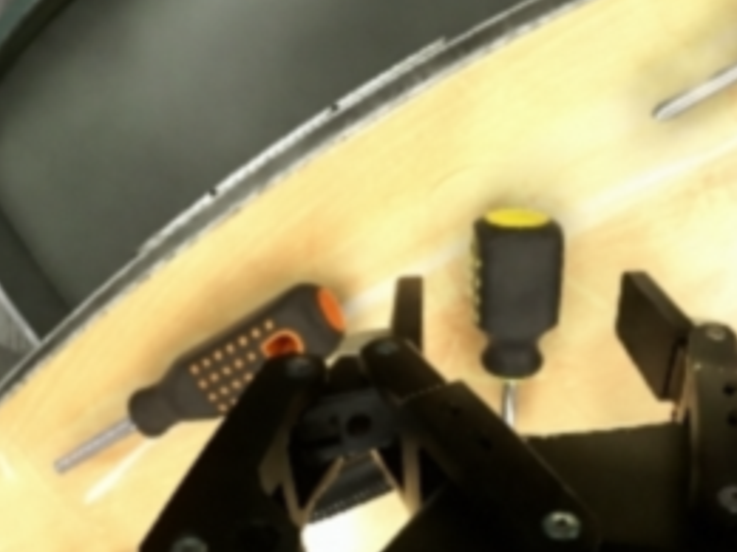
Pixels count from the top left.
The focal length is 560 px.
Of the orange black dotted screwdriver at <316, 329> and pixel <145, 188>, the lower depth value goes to the orange black dotted screwdriver at <316, 329>.
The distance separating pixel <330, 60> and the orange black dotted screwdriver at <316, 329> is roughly twenty-five centimetres.
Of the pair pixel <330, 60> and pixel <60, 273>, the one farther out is pixel <60, 273>.
